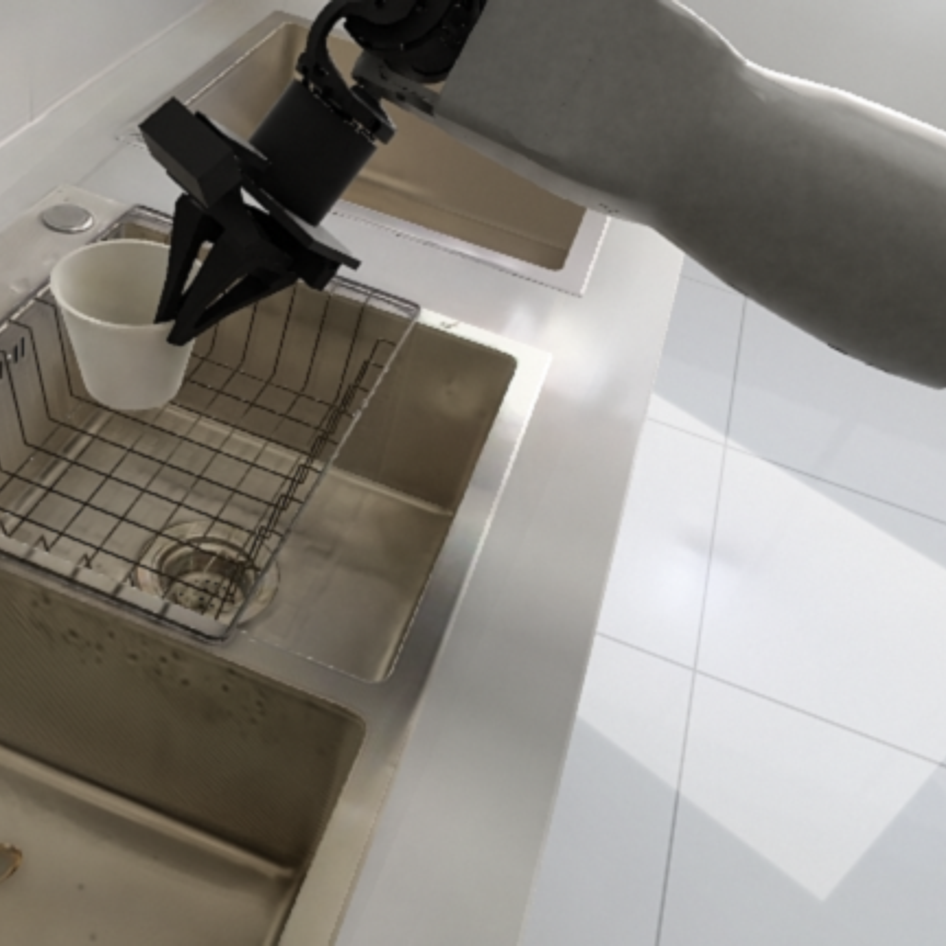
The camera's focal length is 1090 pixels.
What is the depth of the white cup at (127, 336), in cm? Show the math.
True span: about 10.5 cm
Endpoints: (103, 240), (146, 409)
Span in the image = sqrt((146 - 103)^2 + (409 - 240)^2) = 174 px
Distance = focal length * true span / span in the image = 1090 * 10.5 / 174 = 65.8 cm
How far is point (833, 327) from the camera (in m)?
0.502
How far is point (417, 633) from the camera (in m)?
0.624
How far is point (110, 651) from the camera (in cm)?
61.8
